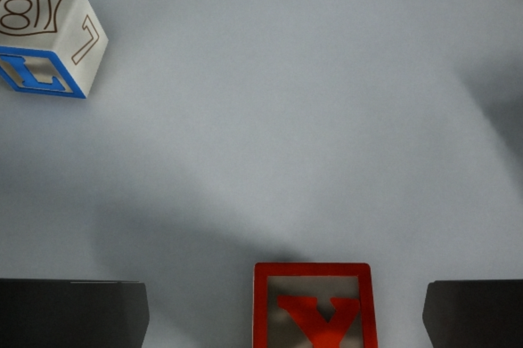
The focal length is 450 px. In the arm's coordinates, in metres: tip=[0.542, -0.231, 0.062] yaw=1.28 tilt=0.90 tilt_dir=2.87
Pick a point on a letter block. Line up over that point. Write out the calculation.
Letter block: pixel (44, 47)
Spot straight below the gripper: (285, 301)
Offset right in the picture: about -0.079 m
Offset up in the picture: about 0.080 m
Picture right, in the arm's axes = (cos(yaw), sin(yaw)) = (cos(1.28), sin(1.28)) = (0.287, 0.958)
Picture up, in the arm's axes = (-sin(yaw), cos(yaw)) = (-0.958, 0.287)
Move = offset right * picture right + offset up * picture up = -0.079 * (0.287, 0.958) + 0.080 * (-0.958, 0.287) = (-0.099, -0.053) m
New position = tip + move = (0.542, -0.231) + (-0.099, -0.053) = (0.443, -0.284) m
Length of the move = sqrt((-0.099)^2 + (-0.053)^2) = 0.112 m
Lined up before the move (within 0.02 m)? 0.112 >= 0.02, so no
